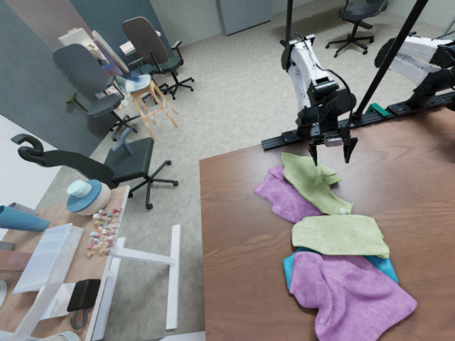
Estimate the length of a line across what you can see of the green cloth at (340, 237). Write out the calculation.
True span: about 13.5 cm
Edge pixels: (340, 255), (342, 214)
Span in pixels = sqrt((342 - 340)^2 + (255 - 214)^2) = 41 px
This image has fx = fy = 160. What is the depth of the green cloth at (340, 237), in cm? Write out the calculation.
Distance from the camera = focal length * true span / span in pixels = 160 * 13.5 / 41 = 52.7 cm
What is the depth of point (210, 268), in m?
0.562
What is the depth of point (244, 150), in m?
0.834
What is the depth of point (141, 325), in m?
1.124
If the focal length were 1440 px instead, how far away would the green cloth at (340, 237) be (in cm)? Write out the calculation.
Distance from the camera = focal length * true span / span in pixels = 1440 * 13.5 / 41 = 474.1 cm
